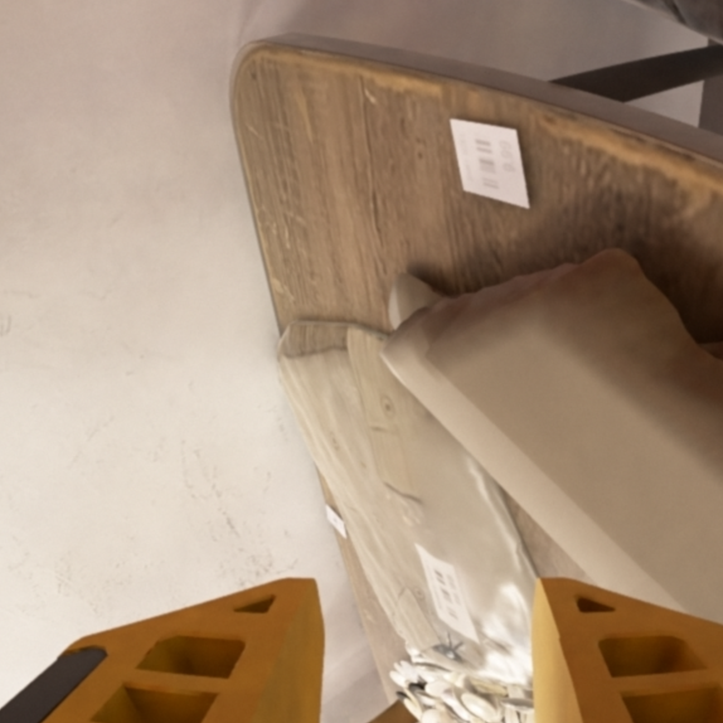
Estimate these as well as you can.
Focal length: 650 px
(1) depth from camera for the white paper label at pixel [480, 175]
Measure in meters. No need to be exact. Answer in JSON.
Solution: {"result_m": 0.27}
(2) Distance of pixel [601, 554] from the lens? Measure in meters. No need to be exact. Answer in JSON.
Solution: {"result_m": 0.25}
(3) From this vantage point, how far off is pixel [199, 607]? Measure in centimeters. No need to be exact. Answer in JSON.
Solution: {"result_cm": 8}
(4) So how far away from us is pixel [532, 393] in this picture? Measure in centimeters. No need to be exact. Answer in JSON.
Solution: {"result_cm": 22}
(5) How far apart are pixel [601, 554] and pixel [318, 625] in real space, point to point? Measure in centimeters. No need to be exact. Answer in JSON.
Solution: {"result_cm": 19}
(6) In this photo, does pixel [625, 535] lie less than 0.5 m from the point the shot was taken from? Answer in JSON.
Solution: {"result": true}
